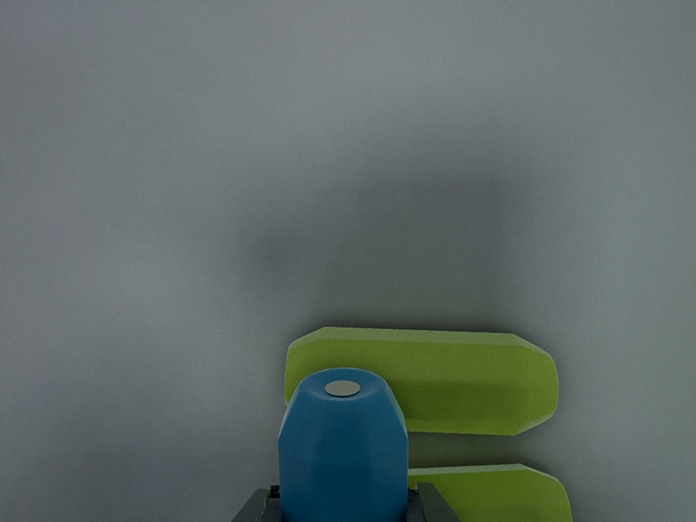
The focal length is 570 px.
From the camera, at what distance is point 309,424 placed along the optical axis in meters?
0.077

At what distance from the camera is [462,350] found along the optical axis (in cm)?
10.8

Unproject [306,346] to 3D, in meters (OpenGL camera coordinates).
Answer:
(-0.008, -0.017, -0.110)

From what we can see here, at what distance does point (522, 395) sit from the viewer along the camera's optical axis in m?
0.105

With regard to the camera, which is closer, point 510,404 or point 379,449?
point 379,449

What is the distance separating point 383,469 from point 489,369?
3.7 centimetres

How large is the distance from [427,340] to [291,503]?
43 mm

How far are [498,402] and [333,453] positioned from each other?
42 millimetres

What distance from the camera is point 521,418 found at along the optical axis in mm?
105

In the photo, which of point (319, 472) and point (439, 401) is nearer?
point (319, 472)

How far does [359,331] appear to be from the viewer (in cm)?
11.5

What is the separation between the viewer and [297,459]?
7.8 cm

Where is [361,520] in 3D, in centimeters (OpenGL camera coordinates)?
(0.2, -3.5, -7.7)

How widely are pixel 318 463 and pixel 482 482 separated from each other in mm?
54

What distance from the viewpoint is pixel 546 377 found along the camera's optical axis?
107 mm

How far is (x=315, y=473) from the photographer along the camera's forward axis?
7.5cm
